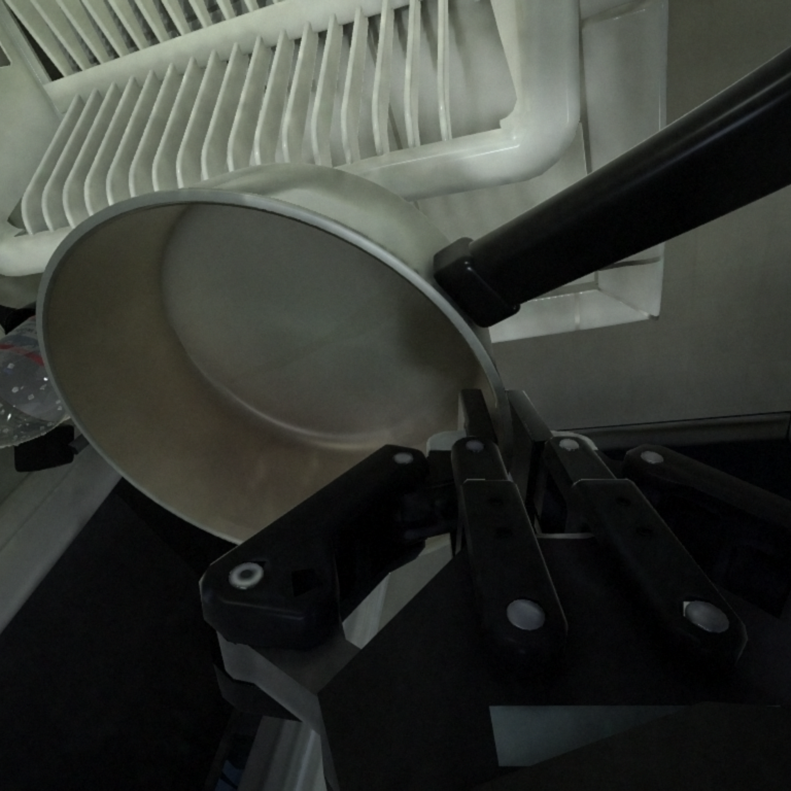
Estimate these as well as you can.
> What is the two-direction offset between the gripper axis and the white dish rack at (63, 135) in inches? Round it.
9 to the left, 4 up
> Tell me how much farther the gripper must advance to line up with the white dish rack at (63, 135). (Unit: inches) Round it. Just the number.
7
